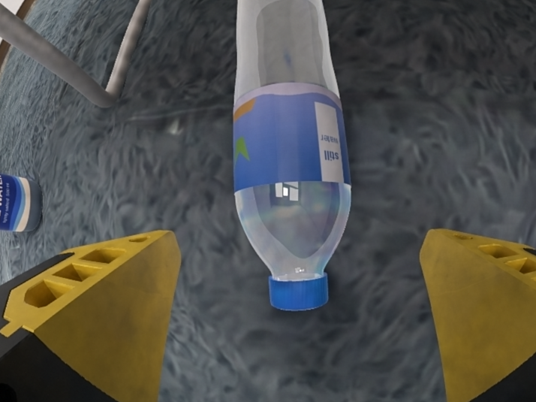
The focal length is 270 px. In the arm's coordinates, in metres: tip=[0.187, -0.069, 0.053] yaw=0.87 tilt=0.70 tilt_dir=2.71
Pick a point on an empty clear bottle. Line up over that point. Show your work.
Empty clear bottle: at (290, 15)
Spot straight below the gripper: (313, 242)
Gap right in the image ≈ -0.009 m
Gap up in the image ≈ 0.117 m
Image right, in the arm's axes = (cos(yaw), sin(yaw)) = (cos(0.87), sin(0.87)) = (0.645, 0.764)
Image up, in the arm's axes = (-sin(yaw), cos(yaw)) = (-0.764, 0.645)
Move = gap right · image right + gap up · image up = -0.009 · (0.645, 0.764) + 0.117 · (-0.764, 0.645) = (-0.095, 0.069) m
New position = tip + move = (0.187, -0.069) + (-0.095, 0.069) = (0.092, 0.000) m
Distance to move = √((-0.095)² + 0.069²) = 0.117 m
Already lined up (within 0.02 m)? 0.117 ≥ 0.02, so no
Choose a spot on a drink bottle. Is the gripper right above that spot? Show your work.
Drink bottle: at (5, 203)
Spot straight below the gripper: (313, 242)
Gap right in the image ≈ -0.326 m
Gap up in the image ≈ 0.021 m
Image right, in the arm's axes = (cos(yaw), sin(yaw)) = (cos(0.87), sin(0.87)) = (0.645, 0.764)
Image up, in the arm's axes = (-sin(yaw), cos(yaw)) = (-0.764, 0.645)
Move = gap right · image right + gap up · image up = -0.326 · (0.645, 0.764) + 0.021 · (-0.764, 0.645) = (-0.226, -0.236) m
New position = tip + move = (0.187, -0.069) + (-0.226, -0.236) = (-0.039, -0.305) m
Distance to move = √((-0.226)² + (-0.236)²) = 0.327 m
Lined up (within 0.02 m)? 0.327 ≥ 0.02, so no
